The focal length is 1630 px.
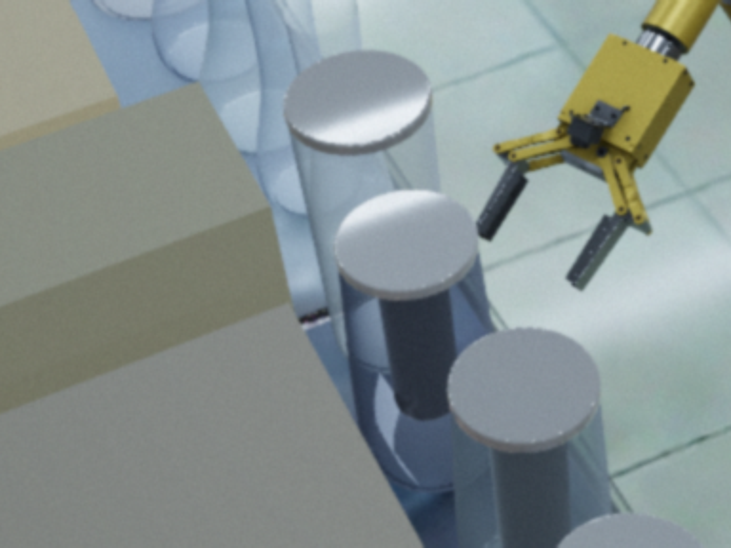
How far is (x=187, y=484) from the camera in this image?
889mm

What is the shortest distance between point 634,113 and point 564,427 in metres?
0.580

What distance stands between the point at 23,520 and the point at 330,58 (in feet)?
1.349

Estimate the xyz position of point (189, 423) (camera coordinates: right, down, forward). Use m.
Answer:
(-0.099, 0.084, 0.919)

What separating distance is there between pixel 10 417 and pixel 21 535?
8.6 centimetres

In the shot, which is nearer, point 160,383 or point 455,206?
point 160,383

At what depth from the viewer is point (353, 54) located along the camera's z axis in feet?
3.727

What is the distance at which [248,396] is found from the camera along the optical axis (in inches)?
36.52

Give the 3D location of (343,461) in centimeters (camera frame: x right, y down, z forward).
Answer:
(-1.2, 10.2, 88.7)

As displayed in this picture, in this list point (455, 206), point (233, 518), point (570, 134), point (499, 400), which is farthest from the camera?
point (570, 134)

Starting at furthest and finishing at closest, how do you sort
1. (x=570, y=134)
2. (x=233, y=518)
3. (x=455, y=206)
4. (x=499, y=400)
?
(x=570, y=134)
(x=455, y=206)
(x=499, y=400)
(x=233, y=518)

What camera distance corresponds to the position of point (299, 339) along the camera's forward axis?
3.128 ft

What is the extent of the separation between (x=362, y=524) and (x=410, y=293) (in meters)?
0.201

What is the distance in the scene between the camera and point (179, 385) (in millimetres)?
940

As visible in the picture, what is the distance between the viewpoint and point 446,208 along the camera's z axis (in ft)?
3.477

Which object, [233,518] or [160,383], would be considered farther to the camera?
[160,383]

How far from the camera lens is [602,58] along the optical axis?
1471 mm

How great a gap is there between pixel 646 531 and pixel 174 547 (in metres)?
0.249

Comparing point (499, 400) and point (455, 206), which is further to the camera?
point (455, 206)

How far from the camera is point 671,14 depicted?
145.2cm

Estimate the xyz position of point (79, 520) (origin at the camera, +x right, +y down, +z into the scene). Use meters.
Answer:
(-0.154, 0.133, 0.881)

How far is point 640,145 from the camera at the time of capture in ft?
4.714

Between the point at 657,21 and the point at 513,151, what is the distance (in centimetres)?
17.4
